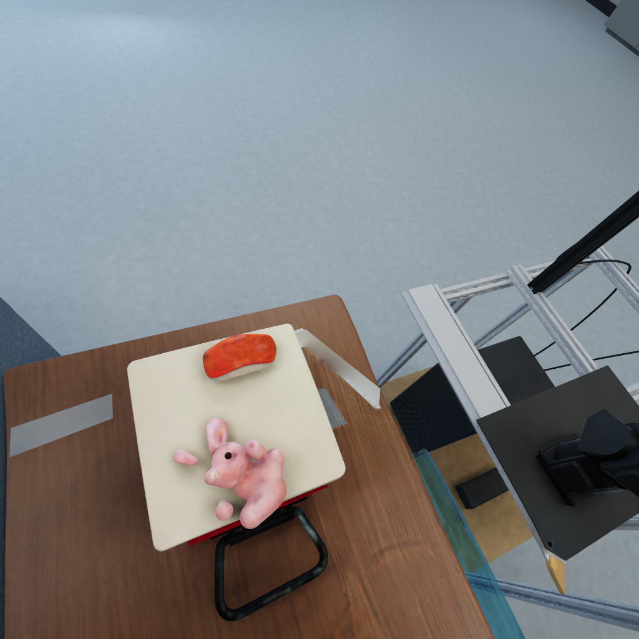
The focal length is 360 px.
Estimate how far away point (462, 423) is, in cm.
74.7
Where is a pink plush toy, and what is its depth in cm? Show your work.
Position in the image: (268, 492)
Endpoints: (206, 423), (278, 507)
Apparent size = √((278 - 206)² + (507 - 423)²) = 111 px
True size ≈ 8.4 cm
Distance = focal length · true size / apparent size = 360 · 8.4 / 111 = 27.2 cm
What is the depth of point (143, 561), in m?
0.33
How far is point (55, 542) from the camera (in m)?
0.32
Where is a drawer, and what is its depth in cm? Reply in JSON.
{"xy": [233, 536], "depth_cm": 30.6}
